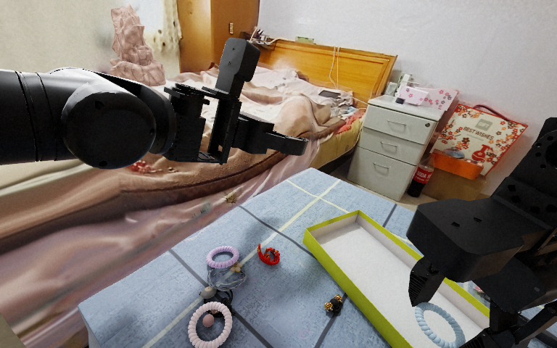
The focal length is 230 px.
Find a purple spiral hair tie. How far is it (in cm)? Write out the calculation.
Pixel: (212, 252)
Edges: (206, 257), (238, 257)
Apparent size = 238 - 206 = 32 px
Physical size ≈ 5.2 cm
Distance = focal length · physical size / apparent size = 230 · 5.2 / 32 = 37.4 cm
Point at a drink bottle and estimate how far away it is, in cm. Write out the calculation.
Pixel: (424, 166)
Edges: (411, 196), (433, 153)
Apparent size = √((433 - 411)² + (196 - 153)²) = 48 px
Physical size ≈ 32.9 cm
Distance = focal length · physical size / apparent size = 230 · 32.9 / 48 = 157.6 cm
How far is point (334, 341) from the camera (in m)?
0.31
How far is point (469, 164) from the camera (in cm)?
148.2
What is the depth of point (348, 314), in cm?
34.4
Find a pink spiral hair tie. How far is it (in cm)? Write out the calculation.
Pixel: (228, 320)
Edges: (189, 324), (231, 324)
Apparent size = 231 - 189 = 42 px
Physical size ≈ 5.3 cm
Distance = focal length · physical size / apparent size = 230 · 5.3 / 42 = 29.0 cm
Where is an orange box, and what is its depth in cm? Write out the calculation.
Pixel: (445, 156)
Edges: (453, 173), (461, 150)
Apparent size = √((461 - 453)² + (173 - 150)²) = 24 px
Physical size ≈ 15.4 cm
Distance = focal length · physical size / apparent size = 230 · 15.4 / 24 = 147.6 cm
